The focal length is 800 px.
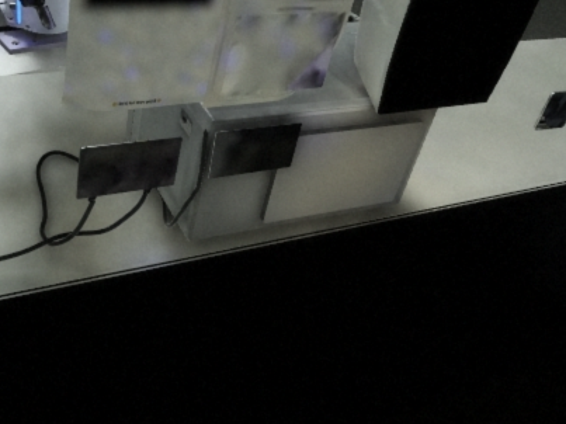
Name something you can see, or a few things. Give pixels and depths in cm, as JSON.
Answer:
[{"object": "socket", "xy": [163, 156], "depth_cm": 112.3}]

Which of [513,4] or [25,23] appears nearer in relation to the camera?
[513,4]

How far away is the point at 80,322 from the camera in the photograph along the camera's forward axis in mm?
1263

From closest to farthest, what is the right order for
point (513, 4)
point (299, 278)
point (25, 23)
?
point (513, 4)
point (299, 278)
point (25, 23)

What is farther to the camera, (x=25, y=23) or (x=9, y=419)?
(x=25, y=23)

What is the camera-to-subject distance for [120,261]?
4.112ft

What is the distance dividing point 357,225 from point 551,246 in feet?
2.263

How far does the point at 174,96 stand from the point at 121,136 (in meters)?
0.471

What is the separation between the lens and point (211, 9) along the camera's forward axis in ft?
3.293

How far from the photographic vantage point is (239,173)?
1220mm

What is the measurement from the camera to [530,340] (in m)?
2.256

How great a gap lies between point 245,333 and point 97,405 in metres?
0.297

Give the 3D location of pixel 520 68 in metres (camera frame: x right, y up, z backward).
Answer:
(0.637, 0.385, -2.153)

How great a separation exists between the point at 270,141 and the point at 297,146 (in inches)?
2.59

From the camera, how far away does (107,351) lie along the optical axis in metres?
1.345

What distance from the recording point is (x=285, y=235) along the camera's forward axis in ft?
4.574

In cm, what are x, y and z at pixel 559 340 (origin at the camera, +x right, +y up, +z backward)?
(82.9, -38.5, -237.3)

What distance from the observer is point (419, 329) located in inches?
73.39
